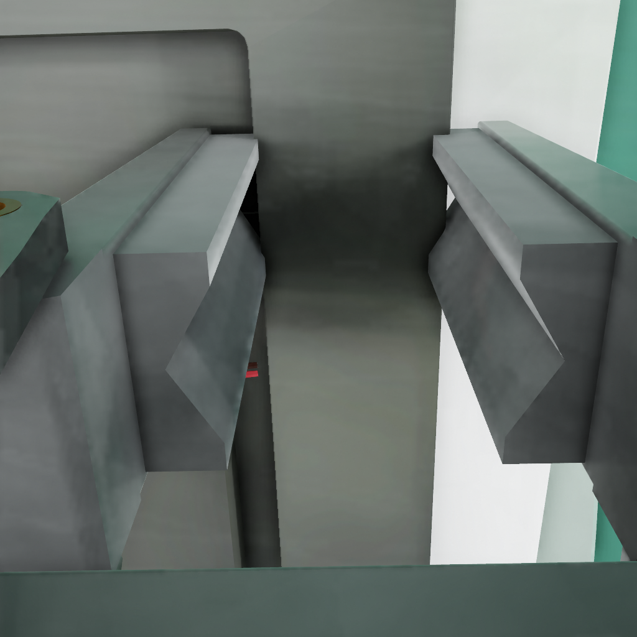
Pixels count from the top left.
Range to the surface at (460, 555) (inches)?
6.6in
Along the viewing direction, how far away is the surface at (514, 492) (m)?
0.159m
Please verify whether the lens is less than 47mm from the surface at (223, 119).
no
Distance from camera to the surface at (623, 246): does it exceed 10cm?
no
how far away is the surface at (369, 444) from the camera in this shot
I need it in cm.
12.5cm
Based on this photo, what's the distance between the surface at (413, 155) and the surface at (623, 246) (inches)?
2.1in
